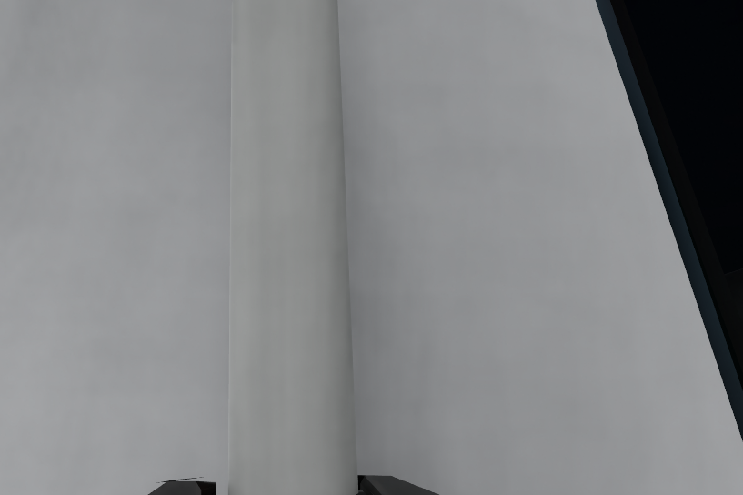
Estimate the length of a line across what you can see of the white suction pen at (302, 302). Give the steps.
Actual size ≈ 1.2 cm
Edges: (229, 302), (349, 302)
Size in the image = 349 − 229 = 120 px
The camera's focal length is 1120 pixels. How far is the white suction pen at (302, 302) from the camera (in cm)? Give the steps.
Depth = focal length × actual size ÷ size in the image = 1120 × 1.2 ÷ 120 = 11.2 cm
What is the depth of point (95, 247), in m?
0.164
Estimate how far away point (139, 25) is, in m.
0.180
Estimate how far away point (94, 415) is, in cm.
15.3
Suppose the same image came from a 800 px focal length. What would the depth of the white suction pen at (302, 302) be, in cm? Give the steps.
Depth = focal length × actual size ÷ size in the image = 800 × 1.2 ÷ 120 = 8.0 cm
